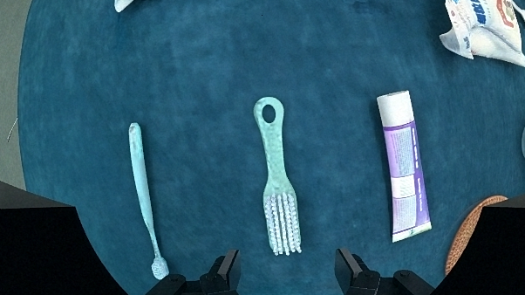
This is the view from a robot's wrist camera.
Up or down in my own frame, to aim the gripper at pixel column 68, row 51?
Up
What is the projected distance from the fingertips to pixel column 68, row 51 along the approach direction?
8.2 centimetres
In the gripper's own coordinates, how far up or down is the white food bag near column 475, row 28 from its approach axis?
Up 21.3 centimetres
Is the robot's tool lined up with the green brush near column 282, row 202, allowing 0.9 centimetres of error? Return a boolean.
False
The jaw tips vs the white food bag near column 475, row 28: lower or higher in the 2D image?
Lower
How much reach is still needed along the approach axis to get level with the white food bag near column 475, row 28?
4.7 centimetres
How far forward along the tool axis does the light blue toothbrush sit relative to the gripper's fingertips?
8.5 centimetres
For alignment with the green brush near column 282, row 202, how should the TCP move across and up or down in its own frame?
Left 0.2 centimetres / up 2.2 centimetres
